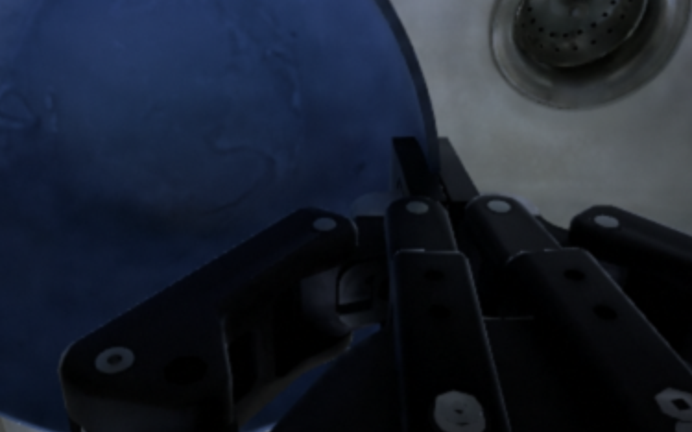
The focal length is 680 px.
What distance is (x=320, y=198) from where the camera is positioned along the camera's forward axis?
0.22m

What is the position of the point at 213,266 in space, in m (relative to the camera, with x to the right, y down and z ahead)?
(-0.022, 0.008, 0.110)

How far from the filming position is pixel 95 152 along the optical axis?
0.22 m

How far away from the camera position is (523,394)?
0.297 feet

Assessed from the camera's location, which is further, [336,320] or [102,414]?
[336,320]

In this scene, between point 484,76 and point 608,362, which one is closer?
point 608,362

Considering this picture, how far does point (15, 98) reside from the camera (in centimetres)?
21.5

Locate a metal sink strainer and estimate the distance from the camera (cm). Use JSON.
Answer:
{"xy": [587, 10], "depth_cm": 43.7}

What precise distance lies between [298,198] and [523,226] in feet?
0.36

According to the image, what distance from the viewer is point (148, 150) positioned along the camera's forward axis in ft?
0.73

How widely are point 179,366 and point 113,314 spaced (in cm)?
15.2

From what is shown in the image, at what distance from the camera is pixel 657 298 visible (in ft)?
0.43

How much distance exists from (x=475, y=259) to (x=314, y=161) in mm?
92

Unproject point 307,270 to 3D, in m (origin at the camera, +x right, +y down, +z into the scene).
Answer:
(-0.007, 0.009, 0.117)

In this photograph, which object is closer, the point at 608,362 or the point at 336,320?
the point at 608,362

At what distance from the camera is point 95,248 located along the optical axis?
0.772ft

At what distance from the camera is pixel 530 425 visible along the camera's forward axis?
8.5 cm

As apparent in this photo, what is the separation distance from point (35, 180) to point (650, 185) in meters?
0.41
